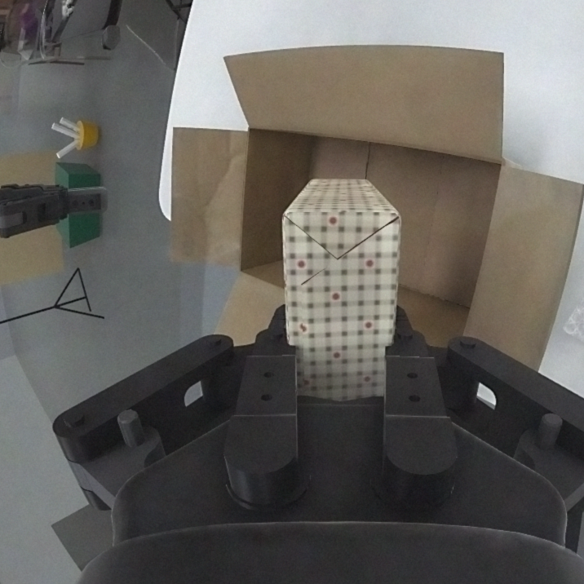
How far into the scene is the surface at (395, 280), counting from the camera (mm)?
101 mm
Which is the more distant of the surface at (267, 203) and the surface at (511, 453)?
the surface at (267, 203)
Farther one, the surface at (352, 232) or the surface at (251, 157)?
the surface at (251, 157)
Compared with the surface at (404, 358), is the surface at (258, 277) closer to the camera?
no
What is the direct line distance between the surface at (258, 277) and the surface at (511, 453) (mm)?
302 mm
